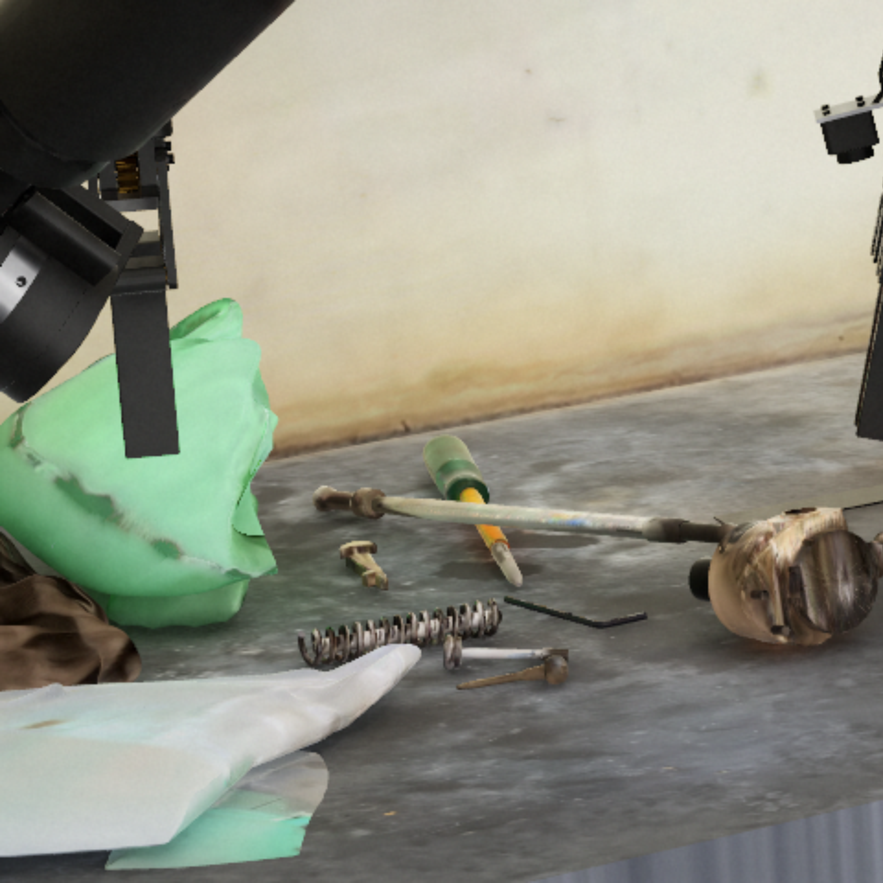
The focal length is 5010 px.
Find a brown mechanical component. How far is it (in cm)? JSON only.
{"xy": [771, 571], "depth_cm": 221.2}
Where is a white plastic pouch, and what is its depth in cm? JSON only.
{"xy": [159, 782], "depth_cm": 201.2}
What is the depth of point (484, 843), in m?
1.982
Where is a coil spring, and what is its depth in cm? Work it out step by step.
Pixel: (330, 646)
Edges: (300, 650), (502, 615)
Apparent size = sqrt((502 - 300)^2 + (650 - 615)^2) = 205 px
Physical size ≈ 9.4 cm
Distance = focal length * physical size / apparent size = 5010 * 9.4 / 205 = 229.7 cm
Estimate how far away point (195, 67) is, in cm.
176.4
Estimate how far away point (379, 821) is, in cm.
202.0
